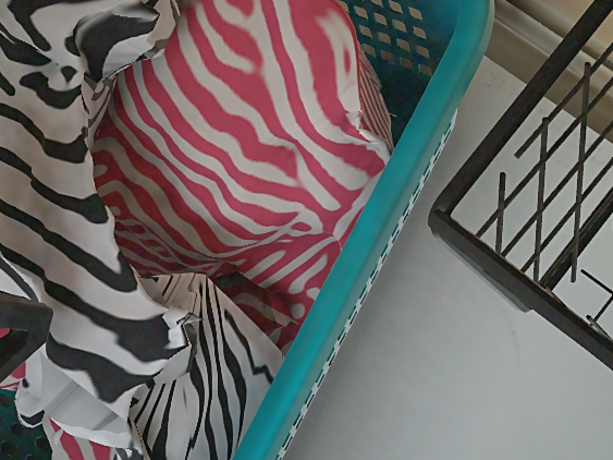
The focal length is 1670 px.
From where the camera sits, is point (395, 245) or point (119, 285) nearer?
point (119, 285)

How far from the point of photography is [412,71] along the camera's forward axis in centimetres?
78.3

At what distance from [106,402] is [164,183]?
0.098m

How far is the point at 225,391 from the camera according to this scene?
2.216 ft

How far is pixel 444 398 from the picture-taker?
74.2cm

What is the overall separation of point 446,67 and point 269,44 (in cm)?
7.4

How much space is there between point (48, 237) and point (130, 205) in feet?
0.174

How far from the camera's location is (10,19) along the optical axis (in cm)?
62.2

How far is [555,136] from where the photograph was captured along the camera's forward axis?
0.770 meters

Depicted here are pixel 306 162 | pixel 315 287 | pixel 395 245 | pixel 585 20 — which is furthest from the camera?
pixel 395 245

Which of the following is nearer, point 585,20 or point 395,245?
point 585,20

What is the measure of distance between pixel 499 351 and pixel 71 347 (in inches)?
8.11

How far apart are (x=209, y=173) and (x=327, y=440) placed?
0.498 ft

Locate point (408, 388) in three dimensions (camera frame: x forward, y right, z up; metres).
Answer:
(0.749, 0.046, -0.071)

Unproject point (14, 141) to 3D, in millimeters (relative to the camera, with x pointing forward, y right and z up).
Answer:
(653, -114, 35)

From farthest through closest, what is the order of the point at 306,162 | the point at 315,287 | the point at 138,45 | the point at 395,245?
the point at 395,245, the point at 315,287, the point at 306,162, the point at 138,45

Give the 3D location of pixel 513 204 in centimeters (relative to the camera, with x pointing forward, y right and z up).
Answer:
(76.5, 9.5, 1.2)

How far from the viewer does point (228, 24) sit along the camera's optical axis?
0.650 metres

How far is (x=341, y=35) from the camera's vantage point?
66.0cm

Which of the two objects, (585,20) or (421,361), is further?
(421,361)

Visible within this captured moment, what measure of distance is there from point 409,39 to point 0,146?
205 millimetres

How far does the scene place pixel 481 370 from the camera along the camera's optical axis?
29.19 inches

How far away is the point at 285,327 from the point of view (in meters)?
0.716
